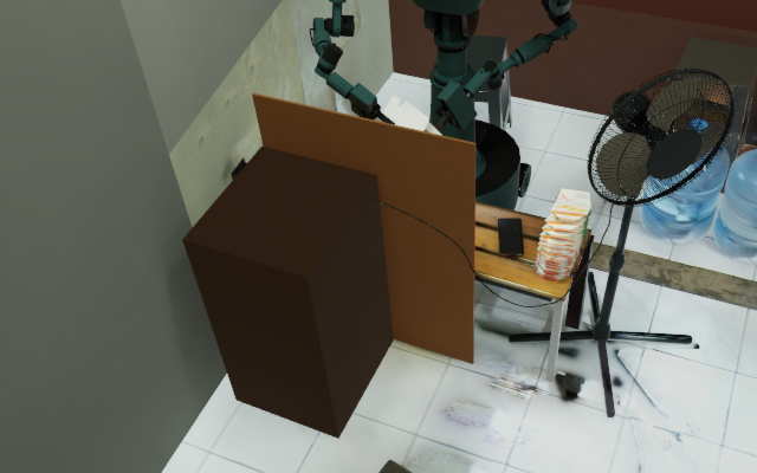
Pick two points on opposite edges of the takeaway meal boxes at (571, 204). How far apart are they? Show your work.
Actual span ≈ 11.0 cm
Opposite edges: (554, 202), (590, 208)
Span in the image = √((590 - 554)² + (208 - 202)²) = 36 px
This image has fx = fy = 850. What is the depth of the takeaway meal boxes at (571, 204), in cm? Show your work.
Distance = focal length × actual span / span in the image = 850 × 11.0 / 36 = 259.7 cm
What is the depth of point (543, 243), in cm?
252.3
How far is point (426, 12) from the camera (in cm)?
277.7
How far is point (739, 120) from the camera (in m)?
3.208
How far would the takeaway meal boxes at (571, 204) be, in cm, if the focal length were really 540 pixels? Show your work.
Distance = focal length × actual span / span in the image = 540 × 11.0 / 36 = 165.0 cm
